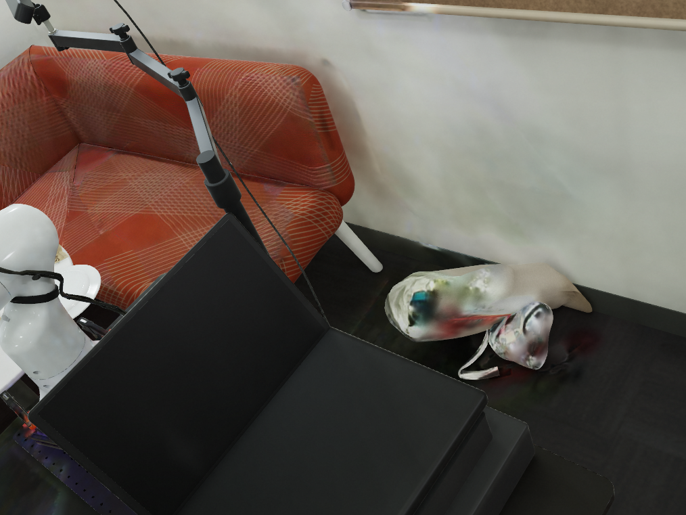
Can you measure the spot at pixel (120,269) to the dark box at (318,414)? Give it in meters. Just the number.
1.28
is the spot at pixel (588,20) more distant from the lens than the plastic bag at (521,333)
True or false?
false
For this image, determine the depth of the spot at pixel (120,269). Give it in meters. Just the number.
2.14
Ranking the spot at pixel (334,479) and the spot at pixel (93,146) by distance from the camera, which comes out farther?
spot at pixel (93,146)
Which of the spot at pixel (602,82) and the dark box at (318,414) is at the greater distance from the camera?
spot at pixel (602,82)
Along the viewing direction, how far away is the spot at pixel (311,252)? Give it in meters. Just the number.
2.11
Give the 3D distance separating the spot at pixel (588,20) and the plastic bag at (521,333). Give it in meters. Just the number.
0.89
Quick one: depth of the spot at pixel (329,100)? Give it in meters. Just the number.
2.14
